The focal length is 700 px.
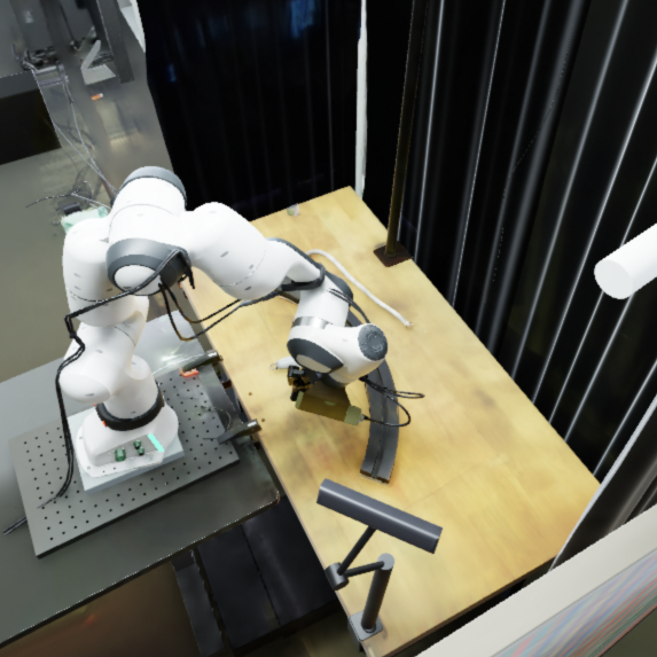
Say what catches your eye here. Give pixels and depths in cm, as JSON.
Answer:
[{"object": "black curved track", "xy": [377, 440], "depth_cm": 156.3}]

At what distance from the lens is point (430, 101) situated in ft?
6.055

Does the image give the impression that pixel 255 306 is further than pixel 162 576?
No

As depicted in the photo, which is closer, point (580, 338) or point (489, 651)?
point (489, 651)

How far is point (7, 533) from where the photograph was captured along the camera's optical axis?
1471mm

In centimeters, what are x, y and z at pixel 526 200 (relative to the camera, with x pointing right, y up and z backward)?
(47.7, 31.1, -166.6)

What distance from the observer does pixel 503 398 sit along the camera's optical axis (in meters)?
1.660

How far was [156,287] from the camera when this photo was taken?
3.336ft

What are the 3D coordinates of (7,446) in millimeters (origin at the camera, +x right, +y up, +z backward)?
(-736, -268, -1599)

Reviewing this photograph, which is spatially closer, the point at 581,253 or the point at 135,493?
the point at 135,493

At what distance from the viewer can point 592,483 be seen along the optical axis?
60.05 inches

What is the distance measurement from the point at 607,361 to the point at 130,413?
41.42 inches

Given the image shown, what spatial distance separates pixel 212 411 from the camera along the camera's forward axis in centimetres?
162.2

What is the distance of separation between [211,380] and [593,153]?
39.28 inches

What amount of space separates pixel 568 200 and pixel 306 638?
1404 mm

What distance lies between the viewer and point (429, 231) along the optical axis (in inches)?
84.09

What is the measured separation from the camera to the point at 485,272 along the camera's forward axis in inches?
78.80

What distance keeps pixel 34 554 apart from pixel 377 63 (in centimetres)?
149.8
